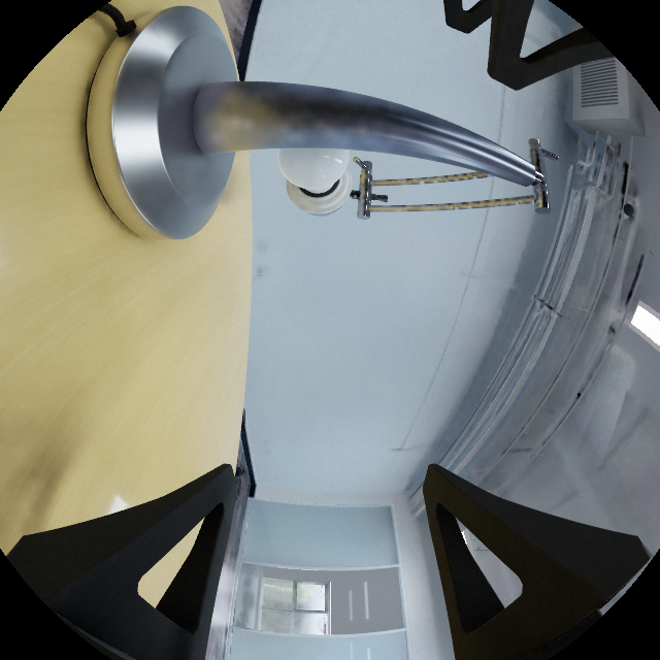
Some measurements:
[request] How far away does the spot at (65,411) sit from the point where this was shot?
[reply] 7.3 centimeters or so.
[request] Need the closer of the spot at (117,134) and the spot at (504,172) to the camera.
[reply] Looks like the spot at (117,134).
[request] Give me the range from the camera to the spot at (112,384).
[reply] That's 11.0 centimeters.
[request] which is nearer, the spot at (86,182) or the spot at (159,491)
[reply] Should be the spot at (86,182).
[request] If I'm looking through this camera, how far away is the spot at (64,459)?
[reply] 6.7 centimeters or so.
